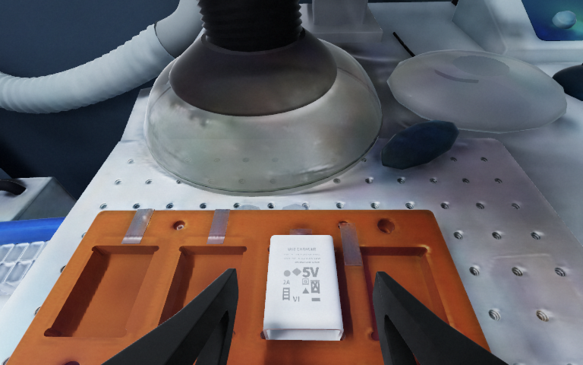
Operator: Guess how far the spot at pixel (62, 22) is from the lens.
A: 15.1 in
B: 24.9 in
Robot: B: 24.9 in
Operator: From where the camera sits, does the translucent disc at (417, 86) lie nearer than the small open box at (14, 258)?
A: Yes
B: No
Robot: A: Yes
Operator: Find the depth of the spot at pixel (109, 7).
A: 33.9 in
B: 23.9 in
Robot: B: 23.9 in
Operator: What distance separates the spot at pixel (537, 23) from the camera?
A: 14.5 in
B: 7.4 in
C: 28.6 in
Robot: A: 14.5 in
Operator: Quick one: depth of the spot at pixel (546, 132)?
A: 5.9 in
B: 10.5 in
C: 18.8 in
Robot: B: 10.5 in
